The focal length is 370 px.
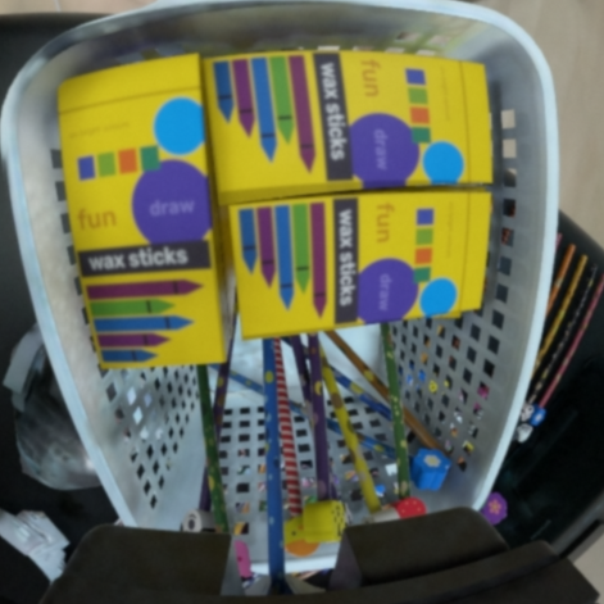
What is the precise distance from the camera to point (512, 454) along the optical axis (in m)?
0.408

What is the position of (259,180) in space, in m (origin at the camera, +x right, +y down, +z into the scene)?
(-0.013, -0.040, 0.116)

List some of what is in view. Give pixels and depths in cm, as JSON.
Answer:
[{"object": "white basket", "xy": [246, 7], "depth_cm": 8.2}, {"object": "blue flower-shaped block", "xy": [427, 463], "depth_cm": 19.0}, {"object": "yellow crayon box", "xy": [385, 141], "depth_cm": 11.7}, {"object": "white papers", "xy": [46, 540], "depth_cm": 27.9}]

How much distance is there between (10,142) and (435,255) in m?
0.152

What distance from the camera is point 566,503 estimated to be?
30.7 cm

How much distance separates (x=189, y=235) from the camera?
114mm

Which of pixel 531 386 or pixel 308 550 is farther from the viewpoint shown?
pixel 531 386

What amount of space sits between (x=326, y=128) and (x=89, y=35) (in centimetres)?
8.1

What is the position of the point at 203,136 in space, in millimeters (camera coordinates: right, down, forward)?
(-29, -51, 104)

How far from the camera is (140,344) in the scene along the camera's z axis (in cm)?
12.6

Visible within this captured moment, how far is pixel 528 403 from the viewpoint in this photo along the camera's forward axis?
36.5 cm

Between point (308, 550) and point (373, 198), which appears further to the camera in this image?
point (308, 550)

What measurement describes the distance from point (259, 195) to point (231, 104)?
0.032 metres

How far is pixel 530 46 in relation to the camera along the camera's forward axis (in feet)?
0.314

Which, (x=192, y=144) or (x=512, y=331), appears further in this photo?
(x=512, y=331)

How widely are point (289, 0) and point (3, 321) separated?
0.329m

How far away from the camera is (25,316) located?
0.255 metres

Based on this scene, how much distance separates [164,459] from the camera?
0.190m
